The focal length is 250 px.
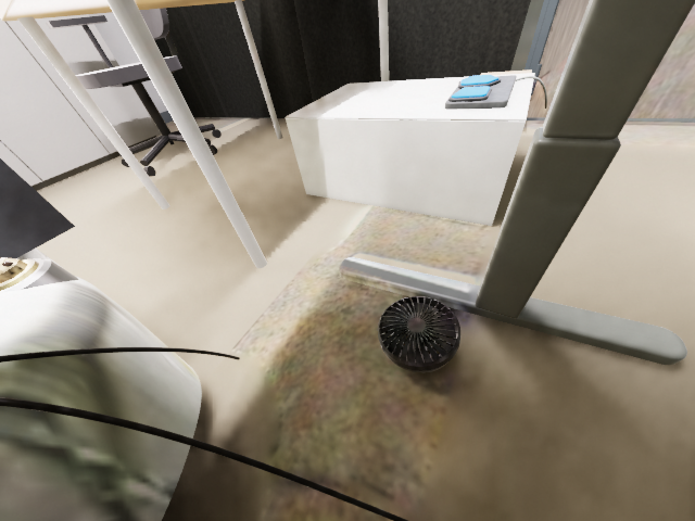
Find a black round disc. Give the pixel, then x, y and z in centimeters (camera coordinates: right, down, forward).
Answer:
(421, 328), at (14.2, 13.0, 48.2)

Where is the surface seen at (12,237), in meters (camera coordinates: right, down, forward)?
(-0.401, -0.028, 0.302)

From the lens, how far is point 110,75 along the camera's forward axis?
1.18 m

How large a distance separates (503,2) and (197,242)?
5.118 ft

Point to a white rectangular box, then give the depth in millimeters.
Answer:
[413, 131], 688 millimeters

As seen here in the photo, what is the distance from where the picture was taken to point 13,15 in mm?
665

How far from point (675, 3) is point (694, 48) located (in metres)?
1.38

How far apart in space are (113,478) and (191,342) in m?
0.36

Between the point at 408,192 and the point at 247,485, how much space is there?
2.630 feet

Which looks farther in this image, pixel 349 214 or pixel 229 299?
pixel 349 214

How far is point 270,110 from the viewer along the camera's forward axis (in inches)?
59.65

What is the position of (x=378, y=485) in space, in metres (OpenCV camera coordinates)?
(0.047, 0.342, 0.382)

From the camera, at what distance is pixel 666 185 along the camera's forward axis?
78.6 centimetres

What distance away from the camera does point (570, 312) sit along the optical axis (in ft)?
1.64

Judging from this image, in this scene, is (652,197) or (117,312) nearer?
(117,312)

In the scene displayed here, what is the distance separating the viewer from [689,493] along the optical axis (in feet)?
1.10

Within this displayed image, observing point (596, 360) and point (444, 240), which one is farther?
point (444, 240)

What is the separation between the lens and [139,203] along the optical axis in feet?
4.01

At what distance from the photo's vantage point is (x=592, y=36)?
234 millimetres
